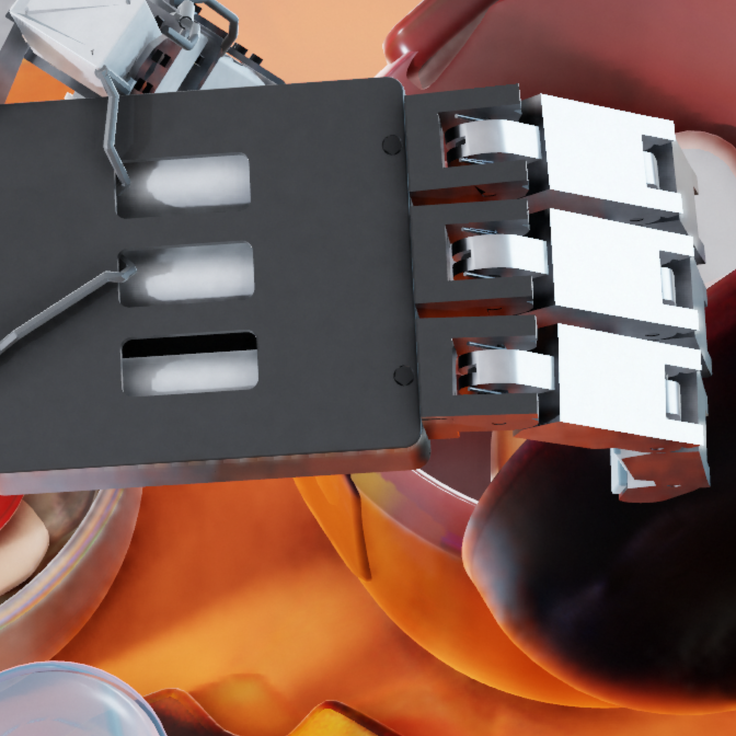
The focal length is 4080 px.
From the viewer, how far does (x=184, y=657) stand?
1705 mm

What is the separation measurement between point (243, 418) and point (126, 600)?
65.6cm

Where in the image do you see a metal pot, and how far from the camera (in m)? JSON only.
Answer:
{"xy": [99, 535], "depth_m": 1.596}

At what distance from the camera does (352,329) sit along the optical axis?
1.073 metres

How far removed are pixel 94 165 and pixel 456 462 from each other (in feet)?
2.040

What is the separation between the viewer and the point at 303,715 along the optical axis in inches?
66.56

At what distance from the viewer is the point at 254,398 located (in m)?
1.072

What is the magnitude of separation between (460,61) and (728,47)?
10.8 centimetres

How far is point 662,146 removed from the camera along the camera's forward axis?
1.136 meters

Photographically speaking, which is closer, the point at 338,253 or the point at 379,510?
the point at 338,253

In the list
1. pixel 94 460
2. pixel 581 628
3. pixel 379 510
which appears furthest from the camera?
pixel 379 510

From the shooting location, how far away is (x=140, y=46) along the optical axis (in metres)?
1.100

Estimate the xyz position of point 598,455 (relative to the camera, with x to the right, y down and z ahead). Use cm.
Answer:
(7.2, 2.7, 126.8)

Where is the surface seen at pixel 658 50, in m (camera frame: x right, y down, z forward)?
(0.118, -0.128, 1.653)

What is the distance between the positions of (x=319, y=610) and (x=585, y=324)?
620 mm

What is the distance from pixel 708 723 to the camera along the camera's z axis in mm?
1675

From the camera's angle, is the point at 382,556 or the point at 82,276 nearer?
the point at 82,276

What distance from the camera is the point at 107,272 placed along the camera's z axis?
107.7 cm
